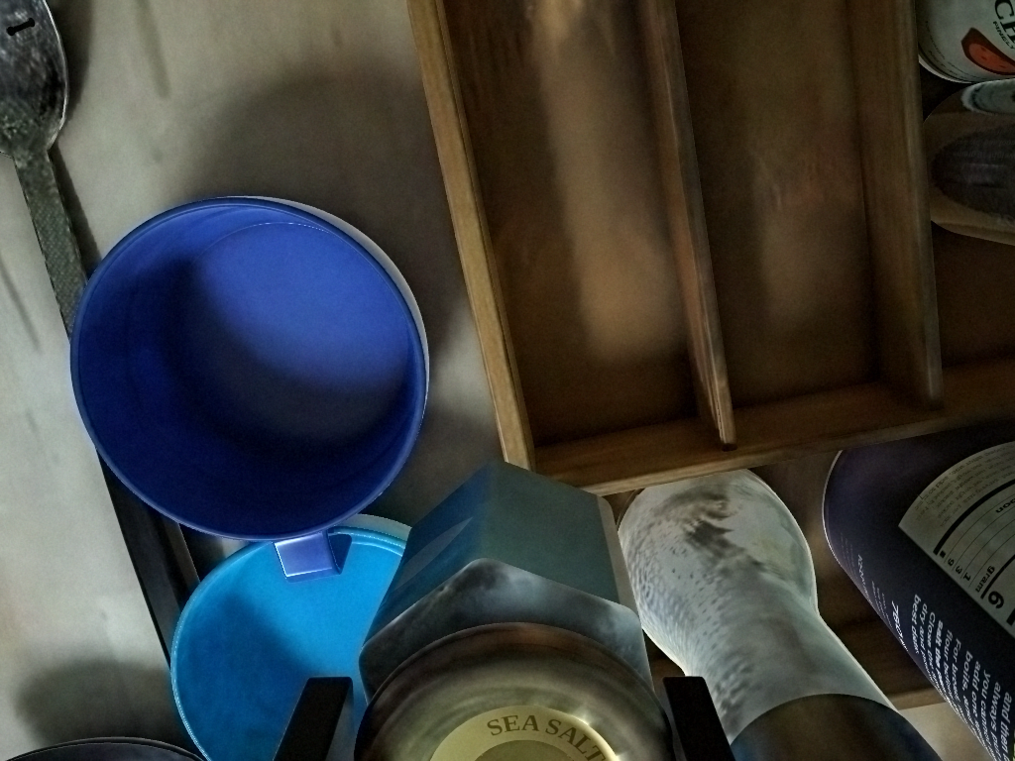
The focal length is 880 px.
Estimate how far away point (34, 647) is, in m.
0.34
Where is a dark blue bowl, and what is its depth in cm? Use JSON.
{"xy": [274, 372], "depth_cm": 31.3}
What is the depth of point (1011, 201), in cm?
22.9
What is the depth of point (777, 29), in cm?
27.6
